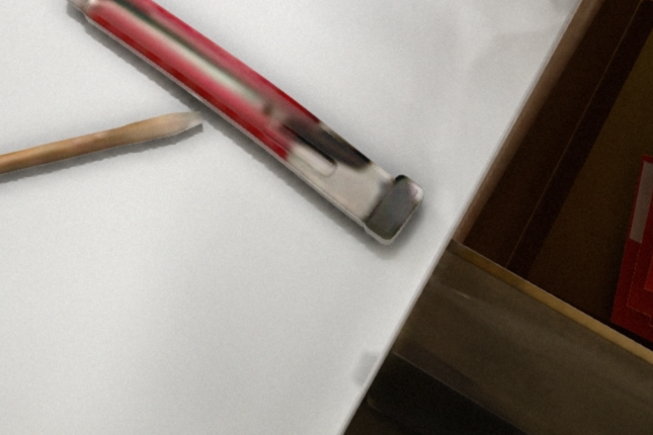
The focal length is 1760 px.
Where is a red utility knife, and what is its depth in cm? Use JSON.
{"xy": [155, 42], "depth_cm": 60.1}
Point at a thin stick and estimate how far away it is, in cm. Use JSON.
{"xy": [83, 145], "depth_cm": 59.6}
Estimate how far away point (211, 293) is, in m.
0.590
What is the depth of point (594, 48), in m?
0.980
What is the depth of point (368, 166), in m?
0.587
